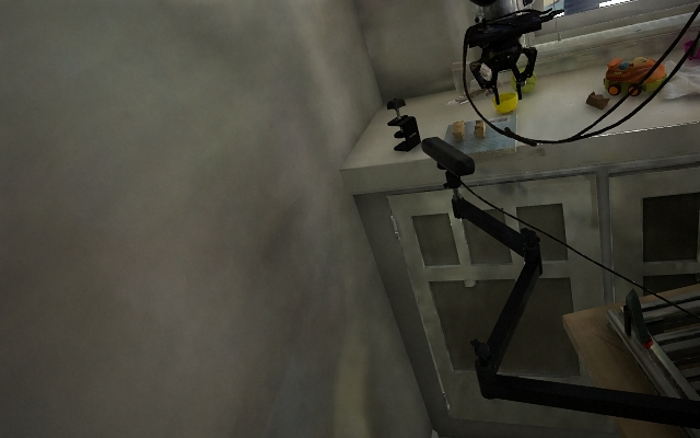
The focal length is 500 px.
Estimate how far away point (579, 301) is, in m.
1.234
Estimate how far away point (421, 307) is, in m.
1.411
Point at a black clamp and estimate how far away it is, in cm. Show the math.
Pixel: (415, 140)
Endpoints: (395, 97), (409, 150)
Size in pixels = sqrt((409 - 395)^2 + (150 - 97)^2) = 55 px
Actual size: about 12.7 cm
Depth = focal length * actual size / size in pixels = 500 * 12.7 / 55 = 115.5 cm
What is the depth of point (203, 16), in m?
0.795
